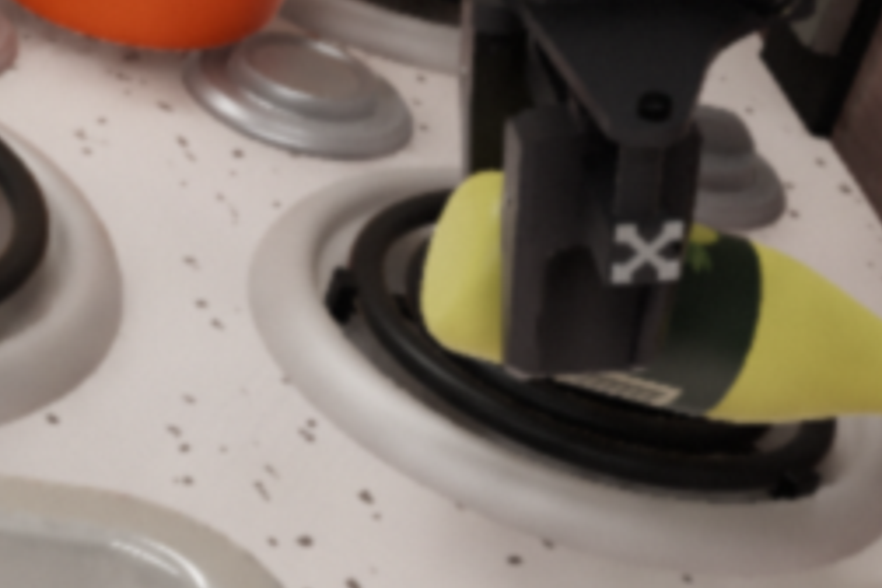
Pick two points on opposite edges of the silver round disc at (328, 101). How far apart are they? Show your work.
Actual size ≈ 5.5 cm
Endpoints: (182, 65), (412, 122)
Size in pixels = sqrt((412 - 182)^2 + (122 - 65)^2) = 237 px
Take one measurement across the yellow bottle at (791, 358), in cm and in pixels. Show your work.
Actual size ≈ 2.8 cm
Endpoints: (774, 423), (815, 270)
Size in pixels = sqrt((815 - 774)^2 + (423 - 270)^2) = 158 px
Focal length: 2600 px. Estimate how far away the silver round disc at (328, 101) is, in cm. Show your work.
Depth = focal length * actual size / size in pixels = 2600 * 5.5 / 237 = 60.3 cm
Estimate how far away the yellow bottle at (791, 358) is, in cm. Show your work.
Depth = focal length * actual size / size in pixels = 2600 * 2.8 / 158 = 46.1 cm
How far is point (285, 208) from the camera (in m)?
0.561
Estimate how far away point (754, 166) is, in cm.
63.2
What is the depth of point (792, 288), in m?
0.453
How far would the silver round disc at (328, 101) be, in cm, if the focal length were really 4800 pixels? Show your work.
Depth = focal length * actual size / size in pixels = 4800 * 5.5 / 237 = 111.4 cm
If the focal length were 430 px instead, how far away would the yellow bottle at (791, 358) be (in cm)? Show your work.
Depth = focal length * actual size / size in pixels = 430 * 2.8 / 158 = 7.6 cm
